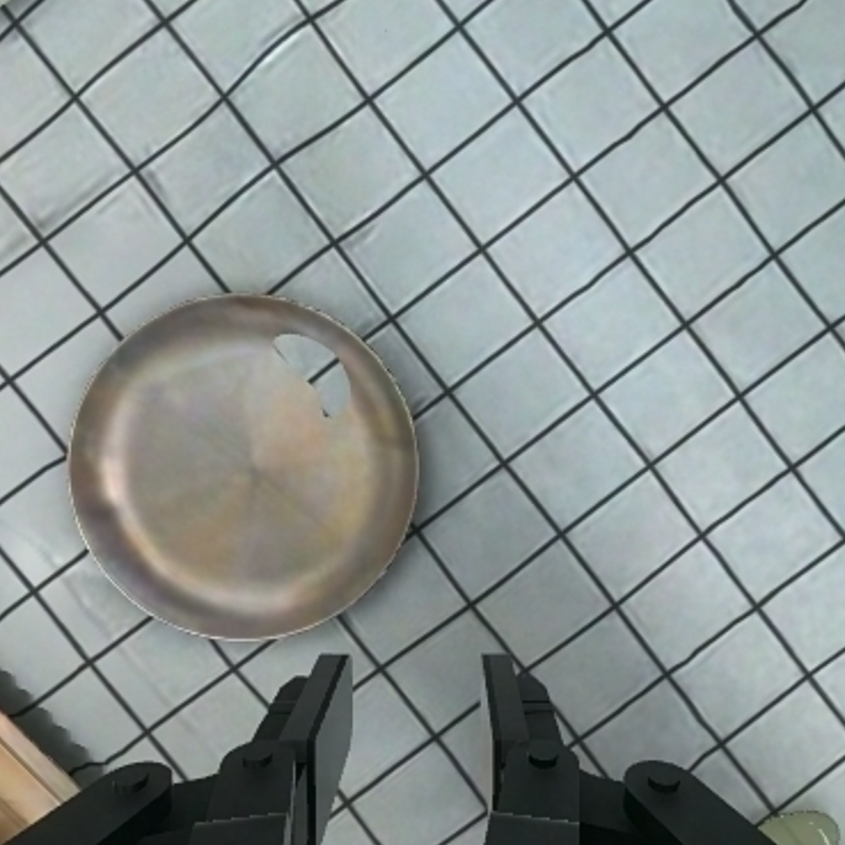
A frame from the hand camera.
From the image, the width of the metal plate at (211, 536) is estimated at 0.139 m.
